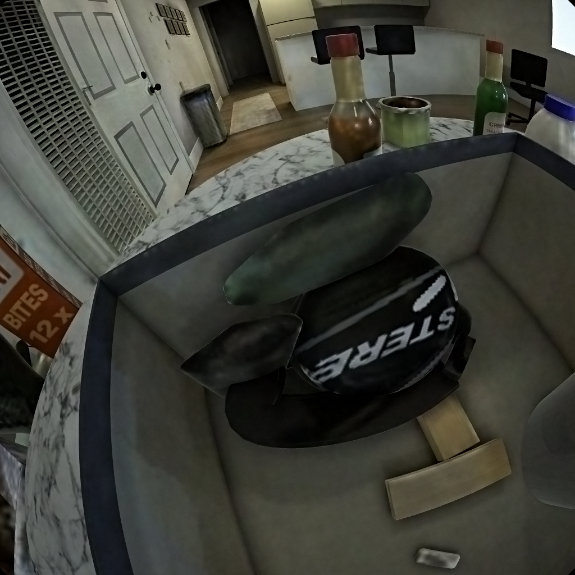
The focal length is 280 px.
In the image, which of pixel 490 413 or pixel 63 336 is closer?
pixel 490 413

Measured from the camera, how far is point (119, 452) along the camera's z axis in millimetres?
80

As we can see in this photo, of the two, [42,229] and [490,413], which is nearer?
[490,413]

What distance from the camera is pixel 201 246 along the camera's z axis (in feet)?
0.414

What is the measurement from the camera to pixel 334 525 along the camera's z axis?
12.0cm

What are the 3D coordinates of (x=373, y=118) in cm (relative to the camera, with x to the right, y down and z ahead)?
(7.1, -13.9, 19.2)

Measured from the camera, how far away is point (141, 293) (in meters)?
0.131

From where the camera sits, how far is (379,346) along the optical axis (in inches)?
5.14

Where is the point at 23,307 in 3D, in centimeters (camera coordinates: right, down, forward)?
(-38.6, 2.9, 27.3)

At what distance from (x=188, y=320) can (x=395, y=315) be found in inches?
4.59

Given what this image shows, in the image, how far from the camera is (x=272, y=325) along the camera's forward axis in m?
0.121

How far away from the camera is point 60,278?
2.424 feet

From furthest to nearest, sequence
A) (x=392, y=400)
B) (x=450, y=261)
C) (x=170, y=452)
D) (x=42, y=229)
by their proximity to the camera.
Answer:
(x=42, y=229) > (x=450, y=261) > (x=392, y=400) > (x=170, y=452)

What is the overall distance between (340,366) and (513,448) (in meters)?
0.137

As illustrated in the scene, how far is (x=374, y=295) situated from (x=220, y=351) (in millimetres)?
80

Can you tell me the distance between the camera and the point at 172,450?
115 mm

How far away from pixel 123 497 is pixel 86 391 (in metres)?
0.043
